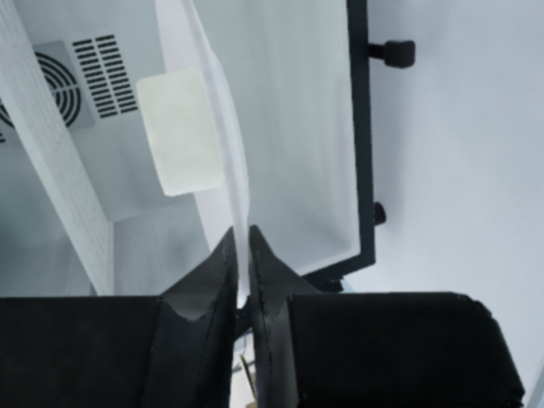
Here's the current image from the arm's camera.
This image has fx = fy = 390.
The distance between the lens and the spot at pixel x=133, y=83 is 46.6 centimetres.
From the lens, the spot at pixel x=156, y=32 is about 45.2 centimetres away.
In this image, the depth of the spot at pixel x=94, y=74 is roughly 44.8 centimetres.
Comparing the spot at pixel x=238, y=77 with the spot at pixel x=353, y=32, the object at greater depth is the spot at pixel x=238, y=77.
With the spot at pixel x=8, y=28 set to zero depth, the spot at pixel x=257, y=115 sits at 18.7 centimetres.
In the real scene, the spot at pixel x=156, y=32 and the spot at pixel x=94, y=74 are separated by 8.5 centimetres, point to point.
